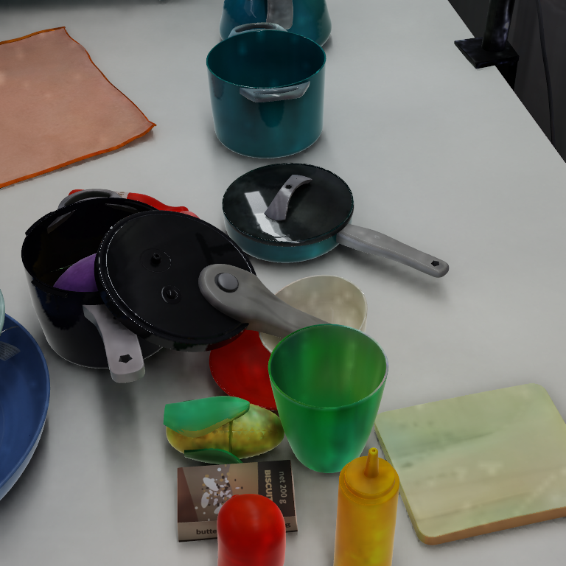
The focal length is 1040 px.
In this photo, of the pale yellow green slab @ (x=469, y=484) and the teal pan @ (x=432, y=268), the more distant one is the teal pan.
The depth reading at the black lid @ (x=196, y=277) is 744 mm.
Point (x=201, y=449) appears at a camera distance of 698 mm.
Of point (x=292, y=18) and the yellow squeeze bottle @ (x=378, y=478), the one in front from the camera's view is the yellow squeeze bottle @ (x=378, y=478).
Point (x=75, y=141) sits 1026 mm from the camera.
